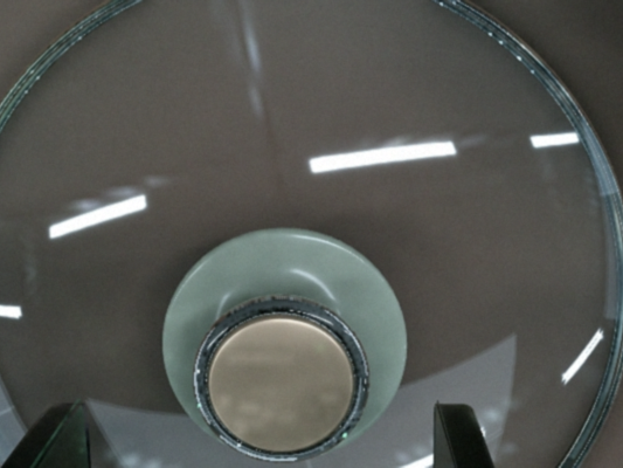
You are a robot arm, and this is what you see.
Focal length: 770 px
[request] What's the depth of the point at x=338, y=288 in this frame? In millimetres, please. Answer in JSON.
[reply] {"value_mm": 218}
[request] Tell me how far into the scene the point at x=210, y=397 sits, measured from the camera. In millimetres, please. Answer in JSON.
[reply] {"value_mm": 200}
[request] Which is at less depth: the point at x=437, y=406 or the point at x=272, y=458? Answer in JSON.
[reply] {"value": "point at x=437, y=406"}
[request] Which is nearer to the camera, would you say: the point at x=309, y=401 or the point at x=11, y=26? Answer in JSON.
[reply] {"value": "point at x=309, y=401"}
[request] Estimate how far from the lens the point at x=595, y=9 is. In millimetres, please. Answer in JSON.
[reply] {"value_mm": 238}
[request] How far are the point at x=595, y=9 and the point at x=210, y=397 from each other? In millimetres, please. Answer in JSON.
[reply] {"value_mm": 163}
